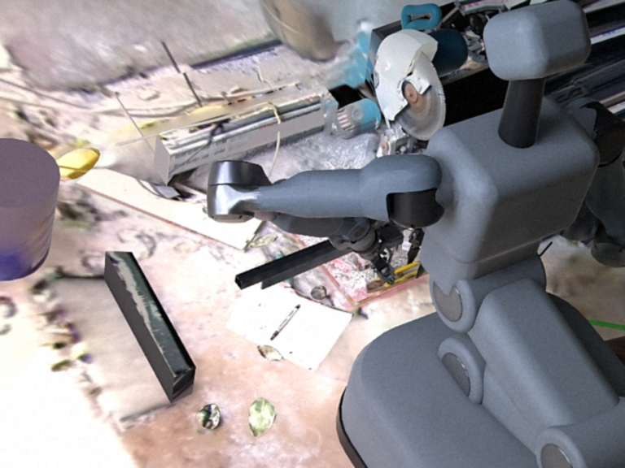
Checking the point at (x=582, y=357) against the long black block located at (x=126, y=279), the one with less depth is the point at (x=582, y=357).
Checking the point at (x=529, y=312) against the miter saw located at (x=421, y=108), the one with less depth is the point at (x=529, y=312).
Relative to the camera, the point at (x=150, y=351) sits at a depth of 3.07 m.
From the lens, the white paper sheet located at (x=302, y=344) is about 3.19 m away.
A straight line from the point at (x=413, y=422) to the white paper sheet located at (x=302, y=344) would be 0.48 m long.
